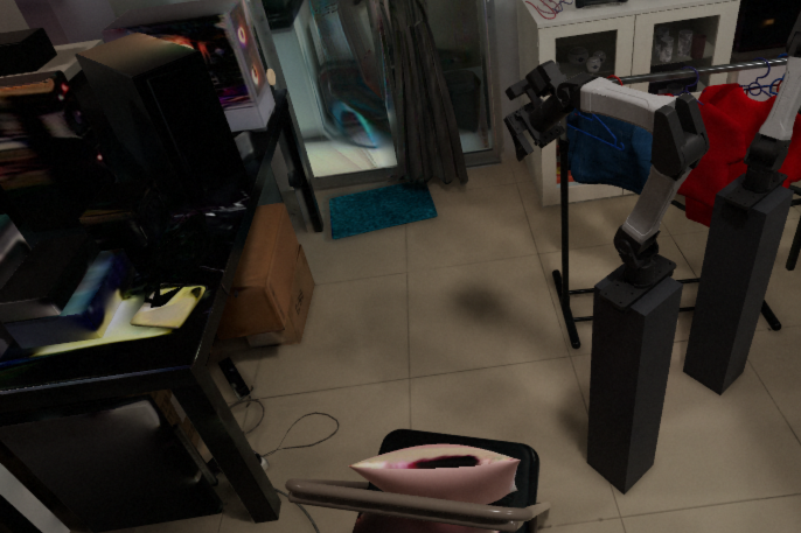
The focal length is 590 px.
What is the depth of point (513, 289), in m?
2.46
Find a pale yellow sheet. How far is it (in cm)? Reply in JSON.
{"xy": [161, 316], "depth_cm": 144.8}
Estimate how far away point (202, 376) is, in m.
1.42
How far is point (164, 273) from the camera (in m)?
1.61
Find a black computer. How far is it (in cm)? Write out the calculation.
Location: (179, 148)
Edge pixels: (128, 35), (209, 195)
Size in the image = √((209 − 128)² + (195 − 35)²) = 179 px
Physical size ≈ 58.5 cm
Distance = focal length × physical size / size in the image = 590 × 58.5 / 179 = 192.8 cm
